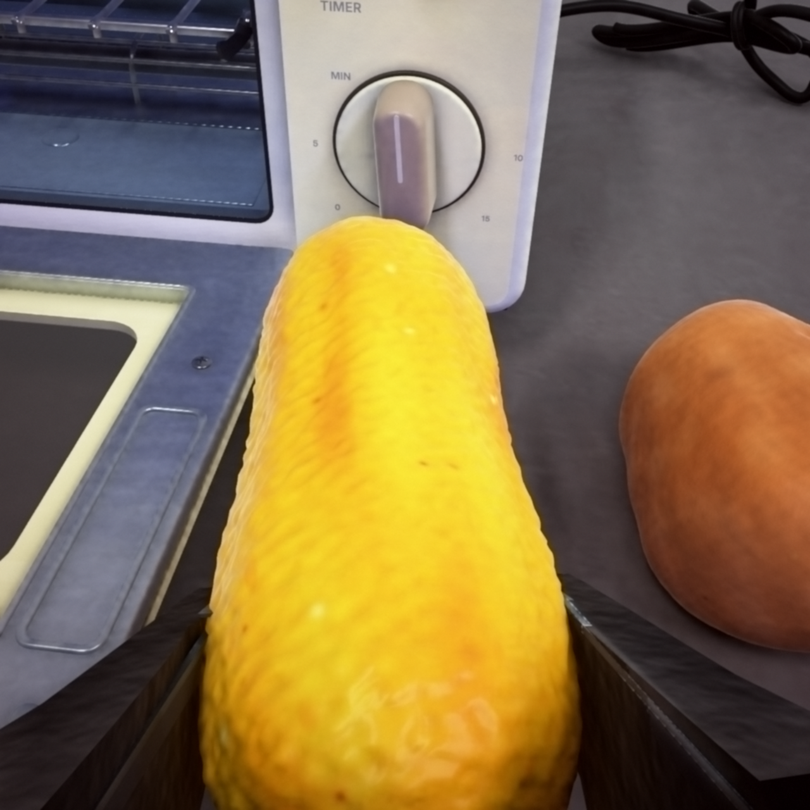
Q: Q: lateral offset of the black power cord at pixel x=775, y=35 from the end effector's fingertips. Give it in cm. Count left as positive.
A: -18.3
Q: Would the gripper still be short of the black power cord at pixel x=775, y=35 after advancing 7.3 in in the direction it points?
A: yes
